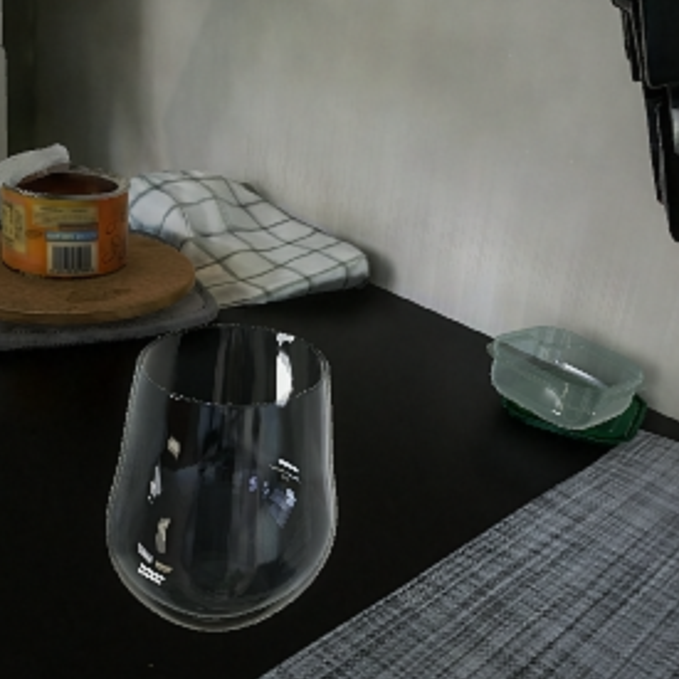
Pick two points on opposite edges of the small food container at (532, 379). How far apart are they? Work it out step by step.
Real span ≈ 9.6 cm
Endpoints: (493, 342), (626, 409)
Span in pixels = √((626 − 493)² + (409 − 342)²) = 149 px
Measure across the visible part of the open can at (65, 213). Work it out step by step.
Real span ≈ 8.6 cm
Endpoints: (2, 230), (127, 197)
Span in pixels = √((127 − 2)² + (230 − 197)²) = 129 px
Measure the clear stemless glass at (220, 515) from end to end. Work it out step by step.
Real span ≈ 11.9 cm
Endpoints: (220, 324), (220, 631)
Span in pixels = 631 − 324 = 307 px
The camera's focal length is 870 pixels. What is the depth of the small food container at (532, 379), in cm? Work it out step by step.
Distance from the camera = focal length × real span ÷ span in pixels = 870 × 9.6 ÷ 149 = 56.1 cm
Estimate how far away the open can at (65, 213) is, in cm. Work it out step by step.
Distance from the camera = focal length × real span ÷ span in pixels = 870 × 8.6 ÷ 129 = 58.0 cm
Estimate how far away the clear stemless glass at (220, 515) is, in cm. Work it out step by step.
Distance from the camera = focal length × real span ÷ span in pixels = 870 × 11.9 ÷ 307 = 33.7 cm
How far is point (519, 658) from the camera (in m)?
0.356
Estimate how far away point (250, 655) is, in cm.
33.8
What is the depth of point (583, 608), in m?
0.391
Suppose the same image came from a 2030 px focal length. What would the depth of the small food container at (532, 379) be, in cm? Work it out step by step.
Distance from the camera = focal length × real span ÷ span in pixels = 2030 × 9.6 ÷ 149 = 130.8 cm
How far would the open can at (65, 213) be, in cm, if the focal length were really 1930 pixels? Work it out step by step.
Distance from the camera = focal length × real span ÷ span in pixels = 1930 × 8.6 ÷ 129 = 128.7 cm
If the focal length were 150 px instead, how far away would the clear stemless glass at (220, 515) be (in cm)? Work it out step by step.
Distance from the camera = focal length × real span ÷ span in pixels = 150 × 11.9 ÷ 307 = 5.8 cm
